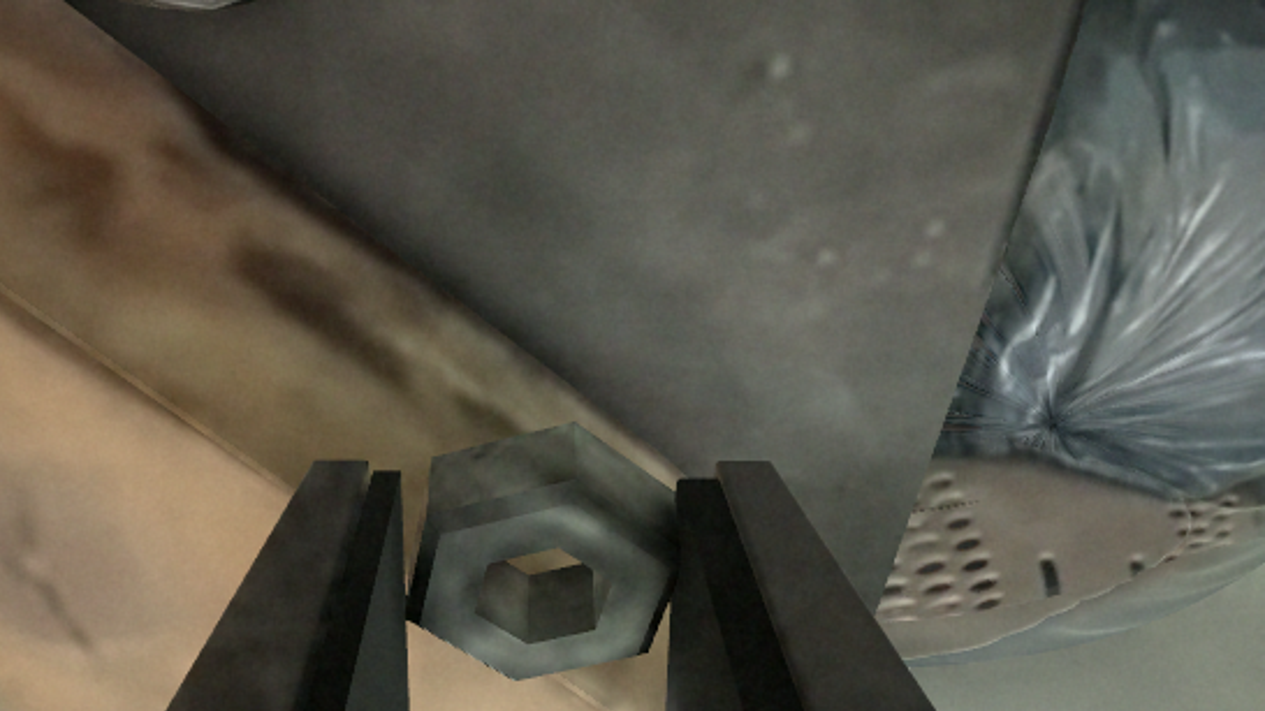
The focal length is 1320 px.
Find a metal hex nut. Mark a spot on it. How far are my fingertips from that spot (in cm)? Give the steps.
Where the fingertips would meet: at (541, 611), depth ≈ 10.0 cm
Metal hex nut: at (464, 568), depth ≈ 9.3 cm
Ahead = object depth − fingertip depth = 9.3 − 10.0 = -0.7 cm
Right of the fingertips ≈ -0.6 cm
Down from the fingertips ≈ -0.4 cm
Straight-line distance = √(ahead² + right² + down²) = √((-0.7)² + (-0.6)² + (-0.4)²) = 1.0 cm
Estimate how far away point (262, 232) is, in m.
0.14
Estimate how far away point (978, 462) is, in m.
0.59
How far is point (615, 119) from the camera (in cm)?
14.9
